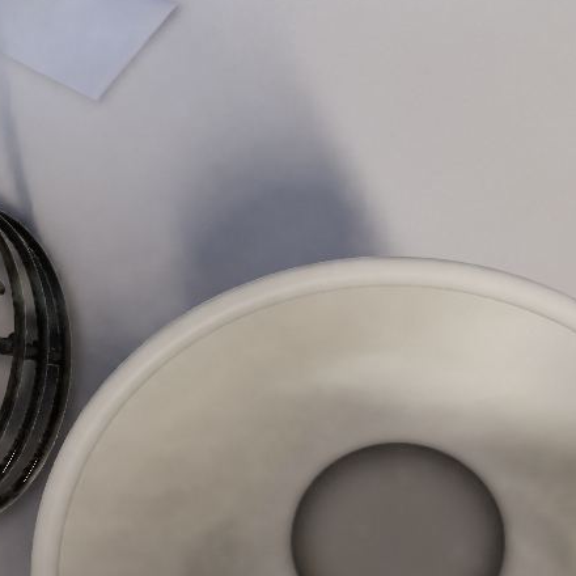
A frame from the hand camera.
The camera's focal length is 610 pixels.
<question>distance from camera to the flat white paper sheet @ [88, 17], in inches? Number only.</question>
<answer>12.9</answer>
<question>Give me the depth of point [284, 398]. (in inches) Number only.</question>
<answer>4.2</answer>
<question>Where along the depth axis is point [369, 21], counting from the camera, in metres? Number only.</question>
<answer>0.297</answer>
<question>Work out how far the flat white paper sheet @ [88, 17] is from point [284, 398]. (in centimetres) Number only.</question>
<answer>30.9</answer>
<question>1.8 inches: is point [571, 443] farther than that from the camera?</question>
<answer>yes</answer>
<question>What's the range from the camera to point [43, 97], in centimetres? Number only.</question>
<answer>31.6</answer>
